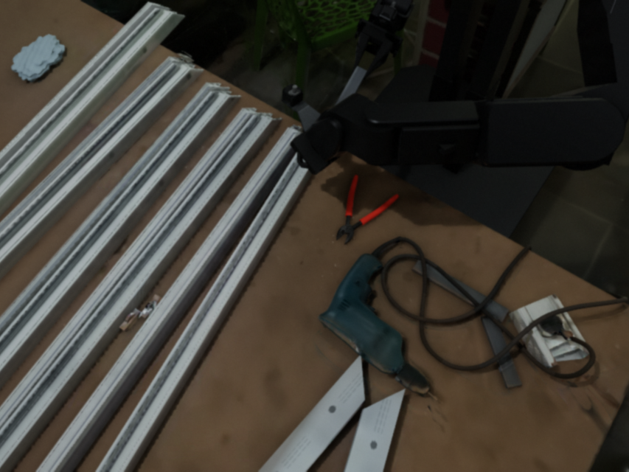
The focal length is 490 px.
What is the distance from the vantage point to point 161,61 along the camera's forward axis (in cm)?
116.5

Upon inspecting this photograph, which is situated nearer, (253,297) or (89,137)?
(253,297)

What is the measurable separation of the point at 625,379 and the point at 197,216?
2.589 feet

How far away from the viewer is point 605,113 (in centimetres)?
60.8

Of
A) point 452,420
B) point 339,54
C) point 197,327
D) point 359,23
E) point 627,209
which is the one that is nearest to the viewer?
point 452,420

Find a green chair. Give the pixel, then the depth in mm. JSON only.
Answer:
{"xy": [295, 25], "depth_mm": 1509}

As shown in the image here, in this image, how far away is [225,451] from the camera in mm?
787

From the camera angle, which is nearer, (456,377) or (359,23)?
(456,377)

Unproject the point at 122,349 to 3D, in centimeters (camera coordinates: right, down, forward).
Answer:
(-34.9, 20.6, 86.9)

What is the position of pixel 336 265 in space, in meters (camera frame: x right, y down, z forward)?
(0.041, 0.056, 0.912)

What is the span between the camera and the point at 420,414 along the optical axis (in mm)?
794

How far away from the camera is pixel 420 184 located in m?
1.52

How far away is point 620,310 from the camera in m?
0.85

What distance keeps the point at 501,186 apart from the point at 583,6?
0.89 meters

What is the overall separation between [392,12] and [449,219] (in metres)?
0.42

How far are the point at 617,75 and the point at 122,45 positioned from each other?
1.00 metres

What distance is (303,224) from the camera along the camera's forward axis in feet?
3.13

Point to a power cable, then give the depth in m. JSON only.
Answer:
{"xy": [556, 312], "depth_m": 0.770}

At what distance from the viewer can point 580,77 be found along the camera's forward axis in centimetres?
197.8

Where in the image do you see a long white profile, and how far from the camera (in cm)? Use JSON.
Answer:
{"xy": [244, 262], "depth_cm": 88.9}
